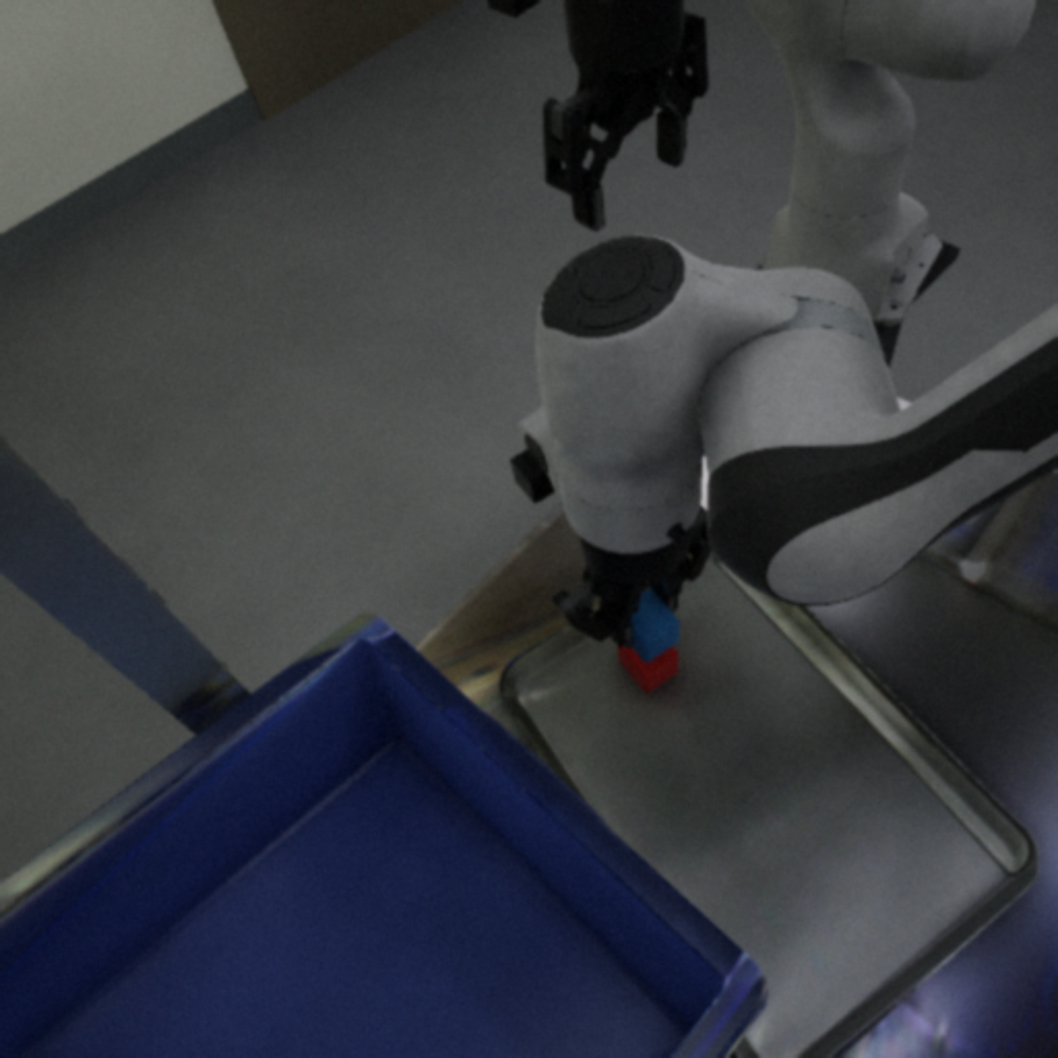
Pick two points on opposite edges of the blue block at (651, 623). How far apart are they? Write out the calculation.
True size ≈ 3.6 cm
Edges: (634, 638), (669, 609)
Size in pixels = √((669 − 634)² + (638 − 609)²) = 45 px
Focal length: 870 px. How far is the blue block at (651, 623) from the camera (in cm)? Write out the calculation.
Distance from the camera = focal length × true size ÷ size in pixels = 870 × 3.6 ÷ 45 = 69.6 cm
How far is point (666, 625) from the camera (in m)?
0.665
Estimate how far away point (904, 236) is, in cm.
94.7
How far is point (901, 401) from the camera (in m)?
0.884
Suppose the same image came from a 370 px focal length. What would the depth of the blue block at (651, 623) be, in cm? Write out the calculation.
Distance from the camera = focal length × true size ÷ size in pixels = 370 × 3.6 ÷ 45 = 29.6 cm
